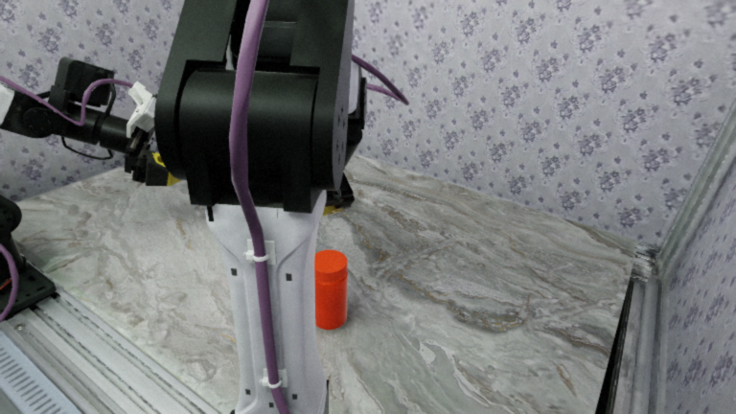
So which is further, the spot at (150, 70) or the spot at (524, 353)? the spot at (150, 70)
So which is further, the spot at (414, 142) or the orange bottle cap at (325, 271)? the spot at (414, 142)
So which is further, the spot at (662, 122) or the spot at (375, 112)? the spot at (375, 112)
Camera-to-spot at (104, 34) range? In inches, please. 38.1 inches
